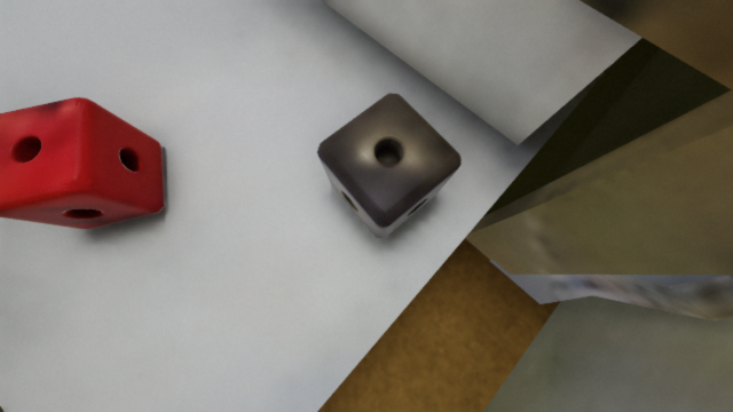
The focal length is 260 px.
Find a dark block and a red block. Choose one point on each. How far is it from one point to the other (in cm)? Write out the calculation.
Dark block: at (407, 166), depth ~ 7.9 cm
Red block: at (95, 160), depth ~ 8.5 cm
Offset across the image ~ 10.1 cm
Depth offset = 8.5 - 7.9 = 0.6 cm
Straight-line distance = sqrt(offset across the image**2 + depth offset**2) = sqrt(10.1**2 + 0.6**2) = 10.1 cm
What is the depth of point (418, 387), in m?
0.181
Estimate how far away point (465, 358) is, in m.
0.184
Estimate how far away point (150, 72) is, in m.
0.131
